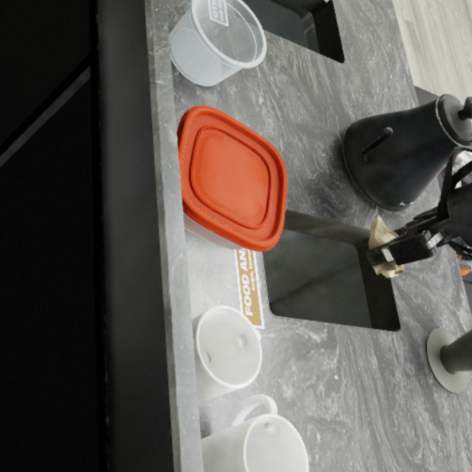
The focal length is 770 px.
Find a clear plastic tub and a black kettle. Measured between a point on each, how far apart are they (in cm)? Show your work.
Clear plastic tub: pixel (205, 30), depth ≈ 103.3 cm
Black kettle: pixel (397, 148), depth ≈ 107.9 cm
Difference across the image ≈ 30.7 cm
Depth difference = 107.9 - 103.3 = 4.6 cm
Distance = √(difference across the image² + depth difference²) = √(30.7² + 4.6²) = 31.0 cm
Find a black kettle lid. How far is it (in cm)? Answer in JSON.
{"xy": [455, 122], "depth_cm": 104.9}
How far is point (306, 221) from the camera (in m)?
1.042
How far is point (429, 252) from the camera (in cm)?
88.9
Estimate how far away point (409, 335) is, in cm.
105.5
